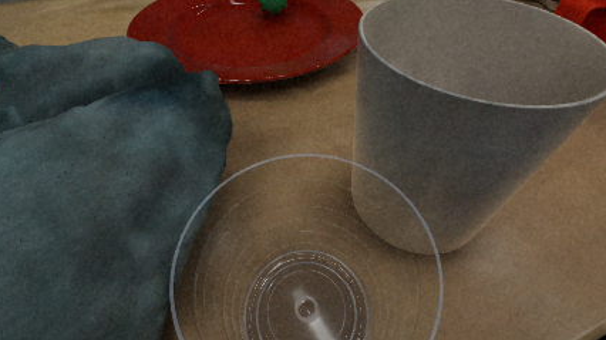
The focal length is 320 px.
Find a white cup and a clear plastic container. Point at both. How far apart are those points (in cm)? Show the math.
White cup: pixel (488, 73), depth ~ 18.1 cm
Clear plastic container: pixel (322, 305), depth ~ 16.2 cm
Offset in the image plane ~ 15.4 cm
Depth offset = 18.1 - 16.2 = 1.9 cm
Total distance = sqrt(offset in the image plane**2 + depth offset**2) = sqrt(15.4**2 + 1.9**2) = 15.5 cm
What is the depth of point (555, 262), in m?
0.18
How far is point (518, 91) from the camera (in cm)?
17.0
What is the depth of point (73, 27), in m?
0.39
